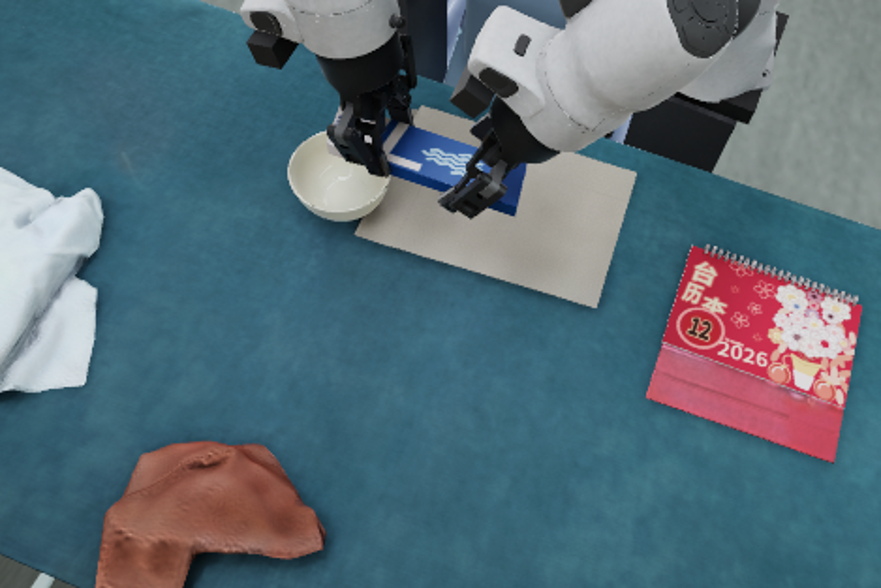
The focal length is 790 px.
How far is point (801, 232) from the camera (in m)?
1.012
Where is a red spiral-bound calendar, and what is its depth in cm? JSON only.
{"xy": [714, 361], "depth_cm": 90.9}
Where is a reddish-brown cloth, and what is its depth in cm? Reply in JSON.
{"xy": [147, 536], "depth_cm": 72.8}
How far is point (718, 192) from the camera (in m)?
1.028
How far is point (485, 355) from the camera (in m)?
0.889
